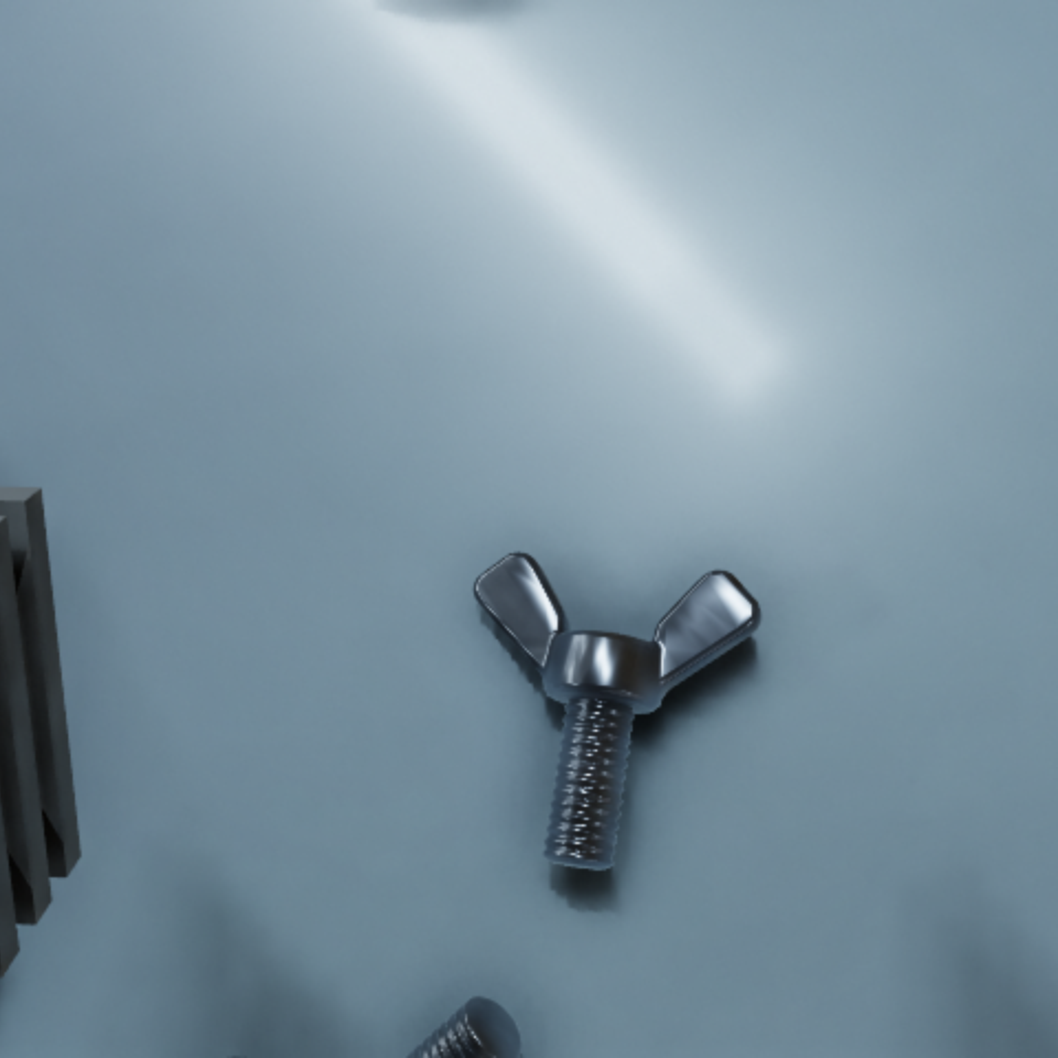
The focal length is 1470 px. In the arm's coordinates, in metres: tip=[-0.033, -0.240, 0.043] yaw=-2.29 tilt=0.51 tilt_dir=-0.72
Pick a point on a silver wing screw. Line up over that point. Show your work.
Silver wing screw: at (710, 611)
Going straight down, the gripper lands at: (618, 725)
Error right in the image: about 0.007 m
Error up in the image: about 0.010 m
Image right, in the arm's axes = (cos(yaw), sin(yaw)) = (cos(-2.29), sin(-2.29)) = (-0.659, -0.752)
Image up, in the arm's axes = (-sin(yaw), cos(yaw)) = (0.752, -0.659)
Move = error right * image right + error up * image up = 0.007 * (-0.659, -0.752) + 0.010 * (0.752, -0.659) = (0.003, -0.012) m
Target = tip + move = (-0.033, -0.240) + (0.003, -0.012) = (-0.030, -0.252) m
Length of the move = sqrt(0.003^2 + (-0.012)^2) = 0.012 m
Lined up before the move (within 0.02 m)? 0.012 < 0.02, so yes
